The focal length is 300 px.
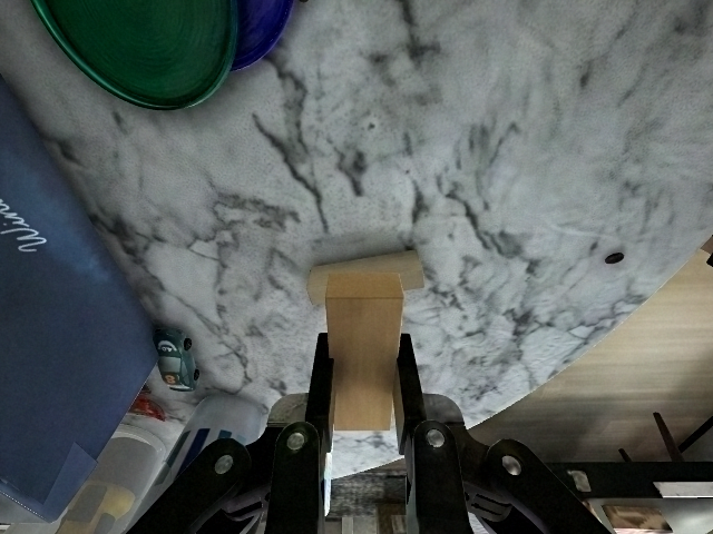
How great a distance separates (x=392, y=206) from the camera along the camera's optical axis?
191 mm

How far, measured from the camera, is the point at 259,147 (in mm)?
172

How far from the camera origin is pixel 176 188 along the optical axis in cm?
18.6

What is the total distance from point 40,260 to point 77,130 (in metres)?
0.07

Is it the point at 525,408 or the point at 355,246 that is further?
the point at 525,408

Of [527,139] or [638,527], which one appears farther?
[638,527]

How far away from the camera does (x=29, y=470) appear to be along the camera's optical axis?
0.489 feet

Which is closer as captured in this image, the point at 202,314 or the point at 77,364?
the point at 77,364

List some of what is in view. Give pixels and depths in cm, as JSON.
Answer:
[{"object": "shoe box lid", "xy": [11, 496], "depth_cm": 14.4}, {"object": "wooden block", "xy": [351, 316], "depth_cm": 10.0}]

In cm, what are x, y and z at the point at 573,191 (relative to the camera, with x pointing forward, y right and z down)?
(18.6, 13.3, -4.6)

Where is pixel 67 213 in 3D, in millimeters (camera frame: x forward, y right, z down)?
(179, -170, -32)

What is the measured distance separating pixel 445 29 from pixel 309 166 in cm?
9.4

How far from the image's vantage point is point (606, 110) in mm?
161

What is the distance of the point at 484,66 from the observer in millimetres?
150

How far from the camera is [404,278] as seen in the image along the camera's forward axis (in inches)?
7.51

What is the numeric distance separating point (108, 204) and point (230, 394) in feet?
0.67

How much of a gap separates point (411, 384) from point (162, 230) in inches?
7.47

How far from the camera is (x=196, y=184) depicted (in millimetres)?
184
